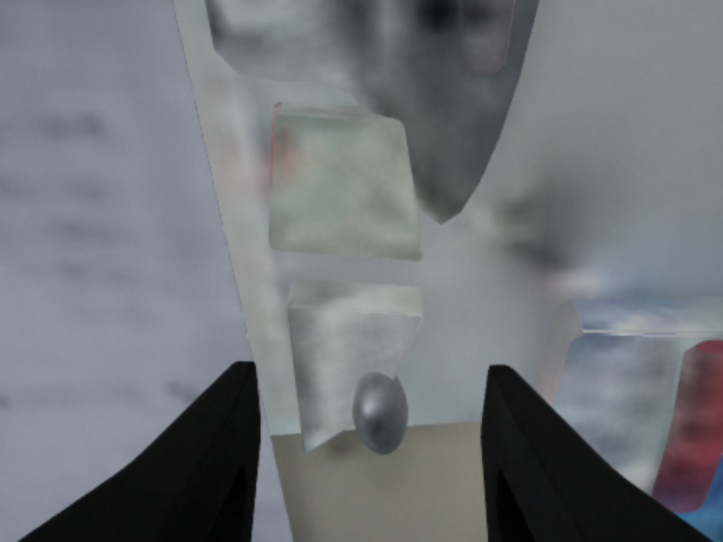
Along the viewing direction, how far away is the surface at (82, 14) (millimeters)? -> It's about 126 mm away.
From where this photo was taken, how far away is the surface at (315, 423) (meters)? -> Roughly 0.17 m from the viewpoint.
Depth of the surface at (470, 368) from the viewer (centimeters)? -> I'd say 17 cm.
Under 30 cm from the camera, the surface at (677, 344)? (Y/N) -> Y
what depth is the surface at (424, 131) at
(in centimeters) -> Roughly 13 cm.
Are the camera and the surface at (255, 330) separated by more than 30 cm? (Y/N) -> N
